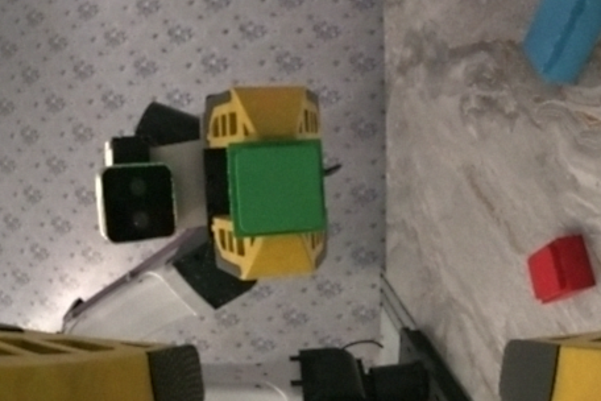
To aim directly at the green toy brick at pixel (x=295, y=174), the end effector must shift, in its own camera frame, up.
Aligning the TCP with the red toy brick at pixel (x=552, y=282) requires a shift to the right.
Along the tool axis, the red toy brick at pixel (x=552, y=282) sits beyond the tool tip by 5 inches.
The forward offset of the green toy brick at pixel (x=295, y=174) from the gripper's fingertips along the tool axis is 2 inches.
Only counting the approach direction, the point at (x=216, y=210) is forward of the fingertip plane by 6 inches.
